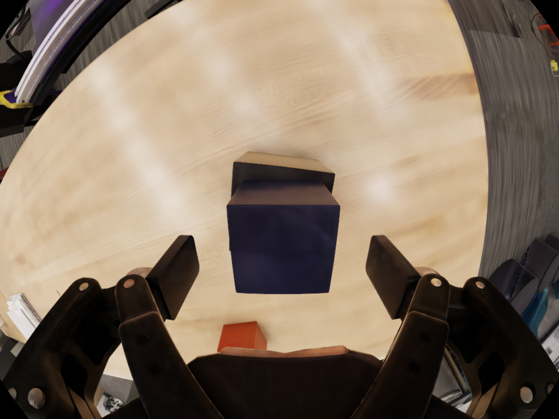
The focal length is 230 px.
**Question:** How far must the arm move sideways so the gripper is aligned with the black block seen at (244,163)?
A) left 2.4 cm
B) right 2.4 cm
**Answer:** A

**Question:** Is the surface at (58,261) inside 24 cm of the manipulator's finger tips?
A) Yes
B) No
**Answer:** B

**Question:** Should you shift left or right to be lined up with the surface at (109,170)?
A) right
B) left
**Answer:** B

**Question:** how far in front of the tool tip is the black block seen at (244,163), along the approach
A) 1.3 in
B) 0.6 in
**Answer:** A

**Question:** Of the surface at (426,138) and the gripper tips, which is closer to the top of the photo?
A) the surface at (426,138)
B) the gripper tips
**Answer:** A

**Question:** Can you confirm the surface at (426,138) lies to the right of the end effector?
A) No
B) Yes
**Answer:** B

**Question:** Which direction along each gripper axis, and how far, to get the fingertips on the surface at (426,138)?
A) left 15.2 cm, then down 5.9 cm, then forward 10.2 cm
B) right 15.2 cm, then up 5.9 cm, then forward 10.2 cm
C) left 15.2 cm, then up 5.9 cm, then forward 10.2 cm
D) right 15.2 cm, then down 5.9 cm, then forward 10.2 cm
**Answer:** B

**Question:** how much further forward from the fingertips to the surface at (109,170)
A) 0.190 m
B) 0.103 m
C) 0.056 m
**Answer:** B

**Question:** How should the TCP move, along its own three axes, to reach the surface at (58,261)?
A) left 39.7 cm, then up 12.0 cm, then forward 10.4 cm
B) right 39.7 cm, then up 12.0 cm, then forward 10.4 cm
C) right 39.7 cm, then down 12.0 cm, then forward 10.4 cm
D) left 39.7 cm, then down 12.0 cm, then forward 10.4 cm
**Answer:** D

